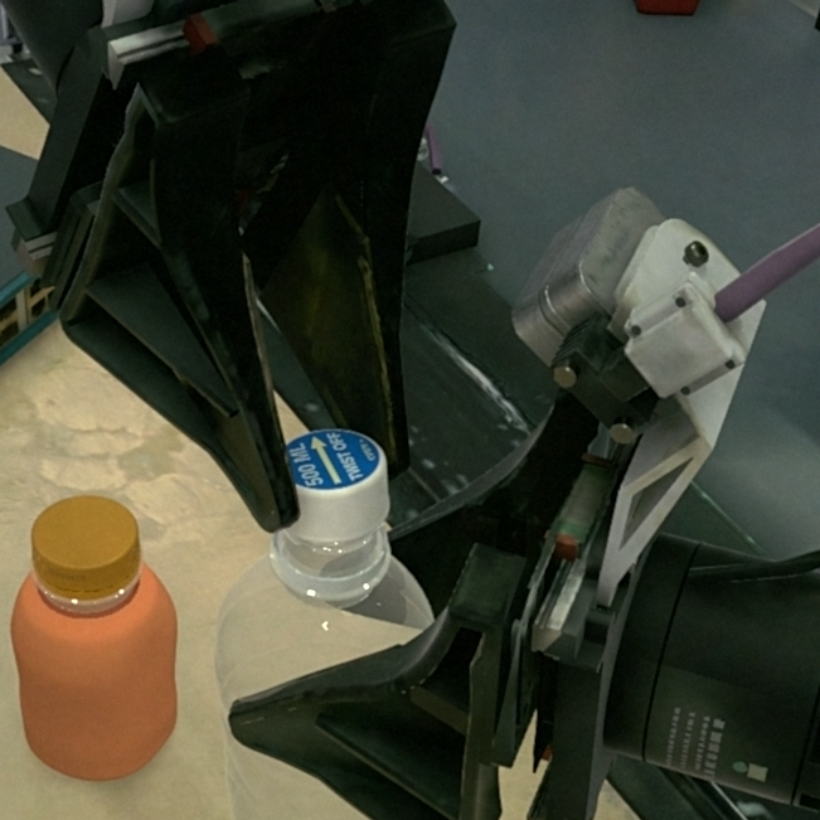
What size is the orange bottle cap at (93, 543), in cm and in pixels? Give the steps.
True span ~ 3.9 cm
Edges: (31, 543), (139, 543)
Span in the image = 139 - 31 = 108 px
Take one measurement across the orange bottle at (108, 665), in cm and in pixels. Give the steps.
True span ~ 6.1 cm
Edges: (19, 674), (176, 660)
Span in the image = sqrt((176 - 19)**2 + (674 - 660)**2) = 158 px
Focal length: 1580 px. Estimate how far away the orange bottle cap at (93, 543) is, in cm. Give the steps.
Distance = focal length * true span / span in the image = 1580 * 3.9 / 108 = 57.1 cm
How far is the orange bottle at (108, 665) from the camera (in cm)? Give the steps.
Distance = focal length * true span / span in the image = 1580 * 6.1 / 158 = 61.0 cm
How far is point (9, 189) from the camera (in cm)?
87.5
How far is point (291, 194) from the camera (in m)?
0.403
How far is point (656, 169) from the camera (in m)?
1.005
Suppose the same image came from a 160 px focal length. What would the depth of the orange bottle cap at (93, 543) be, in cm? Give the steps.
Distance = focal length * true span / span in the image = 160 * 3.9 / 108 = 5.8 cm
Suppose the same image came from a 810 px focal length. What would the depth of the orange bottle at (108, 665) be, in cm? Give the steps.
Distance = focal length * true span / span in the image = 810 * 6.1 / 158 = 31.3 cm
